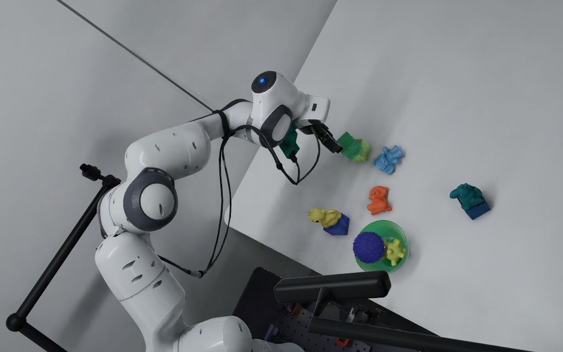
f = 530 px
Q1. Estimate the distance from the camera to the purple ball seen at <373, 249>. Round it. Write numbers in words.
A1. One hundred thirty-eight centimetres

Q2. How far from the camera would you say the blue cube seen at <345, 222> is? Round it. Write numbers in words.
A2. One hundred fifty-seven centimetres

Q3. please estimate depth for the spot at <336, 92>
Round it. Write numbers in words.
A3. One hundred eighty-three centimetres

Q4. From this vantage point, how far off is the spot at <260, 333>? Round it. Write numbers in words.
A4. One hundred forty-eight centimetres

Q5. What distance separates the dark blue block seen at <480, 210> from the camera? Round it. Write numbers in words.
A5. One hundred thirty-five centimetres

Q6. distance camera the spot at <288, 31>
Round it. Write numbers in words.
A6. One hundred eighty-nine centimetres

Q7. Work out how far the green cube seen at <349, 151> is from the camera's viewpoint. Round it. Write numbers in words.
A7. One hundred fifty-eight centimetres

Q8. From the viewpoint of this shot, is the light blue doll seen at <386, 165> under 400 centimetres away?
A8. Yes

